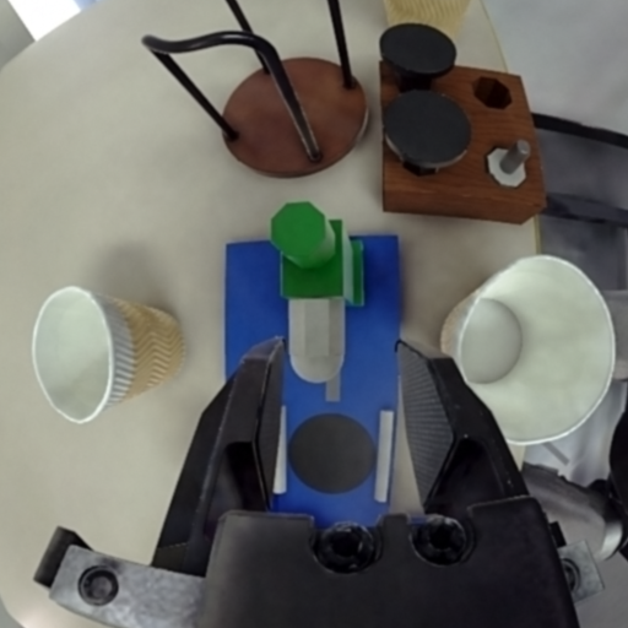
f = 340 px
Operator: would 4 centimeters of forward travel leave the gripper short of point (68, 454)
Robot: Yes.
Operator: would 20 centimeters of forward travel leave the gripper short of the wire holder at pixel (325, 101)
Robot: No.
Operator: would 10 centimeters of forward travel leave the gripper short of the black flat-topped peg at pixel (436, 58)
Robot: No.
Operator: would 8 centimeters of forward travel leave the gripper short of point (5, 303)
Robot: Yes.
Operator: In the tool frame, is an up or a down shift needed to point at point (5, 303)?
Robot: In the gripper's frame, pointing straight at point (5, 303) requires the gripper to move down.
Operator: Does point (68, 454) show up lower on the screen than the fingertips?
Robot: Yes.
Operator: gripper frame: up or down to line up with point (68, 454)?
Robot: In the gripper's frame, the vertical direction toward point (68, 454) is down.
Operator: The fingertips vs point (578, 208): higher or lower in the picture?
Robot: The fingertips are lower in the picture.
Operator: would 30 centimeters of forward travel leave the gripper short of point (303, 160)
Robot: No.
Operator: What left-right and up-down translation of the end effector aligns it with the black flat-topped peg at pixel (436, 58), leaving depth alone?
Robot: The offset is 5 centimeters to the right and 11 centimeters up.
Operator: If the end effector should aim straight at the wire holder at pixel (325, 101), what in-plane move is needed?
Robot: 1 centimeter to the left and 9 centimeters up.
